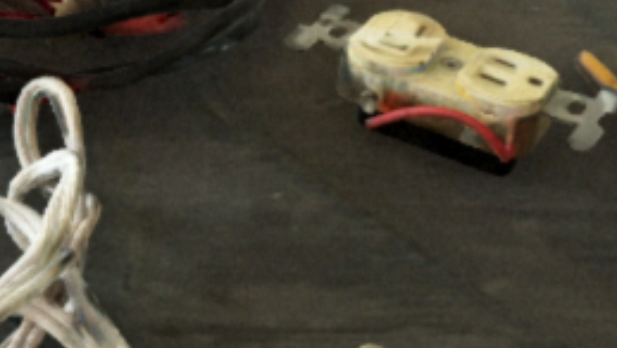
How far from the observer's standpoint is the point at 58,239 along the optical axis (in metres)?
0.292

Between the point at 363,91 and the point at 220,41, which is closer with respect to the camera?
the point at 363,91

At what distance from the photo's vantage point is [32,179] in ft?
1.141

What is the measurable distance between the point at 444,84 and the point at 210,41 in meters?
0.101

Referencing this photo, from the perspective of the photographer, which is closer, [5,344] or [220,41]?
[5,344]

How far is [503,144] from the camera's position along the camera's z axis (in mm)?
352

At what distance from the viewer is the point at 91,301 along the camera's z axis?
0.307 meters

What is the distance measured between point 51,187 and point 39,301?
0.060 m

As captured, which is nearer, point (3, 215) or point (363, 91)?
point (3, 215)

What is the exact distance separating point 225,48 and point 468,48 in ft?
0.309

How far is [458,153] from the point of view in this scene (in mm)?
373

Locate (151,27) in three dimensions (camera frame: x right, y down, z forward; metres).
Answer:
(-0.058, -0.054, 0.408)

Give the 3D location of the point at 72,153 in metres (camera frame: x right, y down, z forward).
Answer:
(-0.070, -0.006, 0.326)

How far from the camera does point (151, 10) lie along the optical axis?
0.376 m

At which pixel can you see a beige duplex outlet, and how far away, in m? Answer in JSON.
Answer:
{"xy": [401, 94], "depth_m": 0.360}

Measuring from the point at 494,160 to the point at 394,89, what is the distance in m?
0.041

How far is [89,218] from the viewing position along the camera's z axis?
1.061 feet

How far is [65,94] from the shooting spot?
344mm
